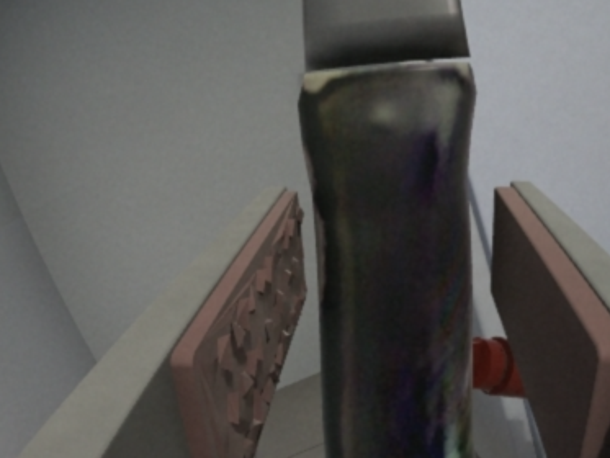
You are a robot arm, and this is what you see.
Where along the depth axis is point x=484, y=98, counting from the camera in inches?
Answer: 39.9 inches
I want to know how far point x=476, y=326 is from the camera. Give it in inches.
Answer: 44.7 inches
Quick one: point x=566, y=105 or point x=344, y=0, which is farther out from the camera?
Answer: point x=566, y=105
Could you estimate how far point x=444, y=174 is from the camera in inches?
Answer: 3.3 inches
